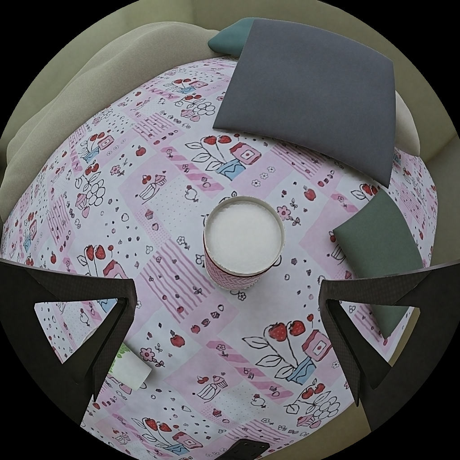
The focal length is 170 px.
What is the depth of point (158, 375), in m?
0.198
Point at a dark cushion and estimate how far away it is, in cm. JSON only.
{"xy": [315, 64], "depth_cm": 20.8}
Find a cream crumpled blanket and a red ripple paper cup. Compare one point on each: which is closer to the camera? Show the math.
Cream crumpled blanket: pixel (161, 51), depth ≈ 38.0 cm
Red ripple paper cup: pixel (254, 240), depth ≈ 12.4 cm
Depths: 12.4 < 38.0
Closer: red ripple paper cup
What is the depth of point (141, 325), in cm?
22.7
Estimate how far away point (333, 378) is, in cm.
17.7
